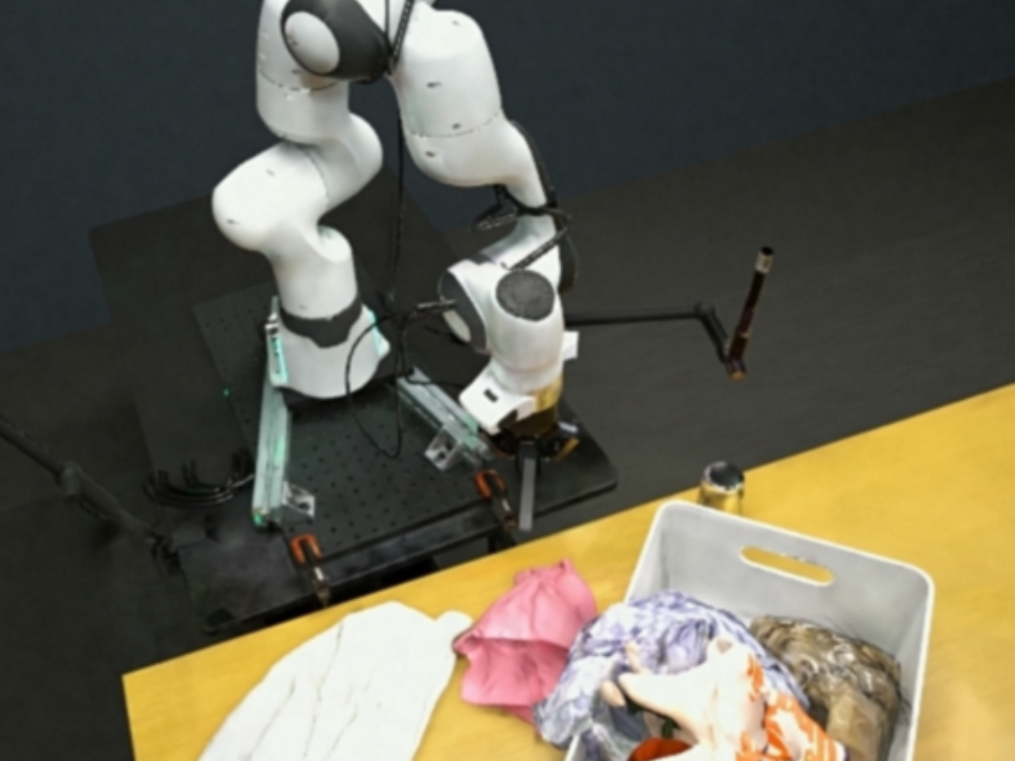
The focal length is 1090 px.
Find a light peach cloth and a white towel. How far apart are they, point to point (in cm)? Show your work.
Light peach cloth: pixel (770, 758), depth ≈ 102.5 cm
White towel: pixel (309, 749), depth ≈ 122.3 cm
Offset across the image ≈ 45.1 cm
Depth offset = 122.3 - 102.5 = 19.8 cm
Distance = √(offset across the image² + depth offset²) = √(45.1² + 19.8²) = 49.3 cm
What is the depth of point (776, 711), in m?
1.017
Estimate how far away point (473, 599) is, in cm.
138.0
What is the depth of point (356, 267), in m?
1.921
